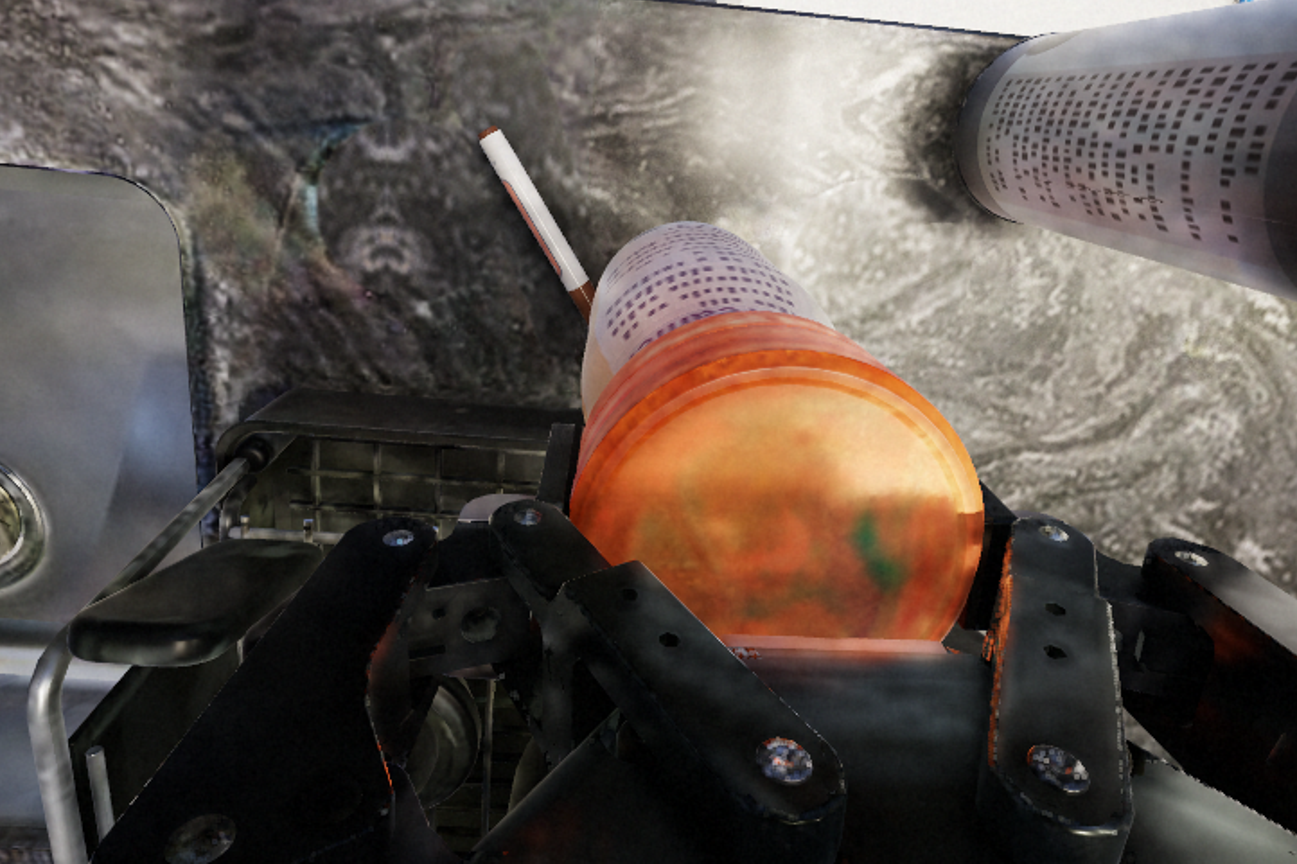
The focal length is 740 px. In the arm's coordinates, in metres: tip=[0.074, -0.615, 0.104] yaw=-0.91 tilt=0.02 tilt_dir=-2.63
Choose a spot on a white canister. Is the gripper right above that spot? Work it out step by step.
White canister: pixel (1217, 139)
Where the gripper would land: (686, 314)
Gap right in the picture ≈ 0.113 m
Gap up in the picture ≈ 0.075 m
Picture right, in the arm's axes = (cos(yaw), sin(yaw)) = (cos(-0.91), sin(-0.91)) = (0.614, -0.790)
Picture up, in the arm's axes = (-sin(yaw), cos(yaw)) = (0.790, 0.614)
Move = gap right · picture right + gap up · picture up = 0.113 · (0.614, -0.790) + 0.075 · (0.790, 0.614) = (0.129, -0.043) m
Target = tip + move = (0.074, -0.615) + (0.129, -0.043) = (0.203, -0.658) m
Length of the move = √(0.129² + (-0.043)²) = 0.136 m
Lined up (within 0.02 m)? 0.136 ≥ 0.02, so no
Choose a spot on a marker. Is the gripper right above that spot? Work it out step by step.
Marker: pixel (518, 180)
Where the gripper would land: (686, 314)
Gap right in the picture ≈ -0.070 m
Gap up in the picture ≈ 0.044 m
Picture right, in the arm's axes = (cos(yaw), sin(yaw)) = (cos(-0.91), sin(-0.91)) = (0.614, -0.790)
Picture up, in the arm's axes = (-sin(yaw), cos(yaw)) = (0.790, 0.614)
Move = gap right · picture right + gap up · picture up = -0.070 · (0.614, -0.790) + 0.044 · (0.790, 0.614) = (-0.008, 0.082) m
Target = tip + move = (0.074, -0.615) + (-0.008, 0.082) = (0.066, -0.533) m
Length of the move = √((-0.008)² + 0.082²) = 0.082 m
Lined up (within 0.02 m)? 0.082 ≥ 0.02, so no
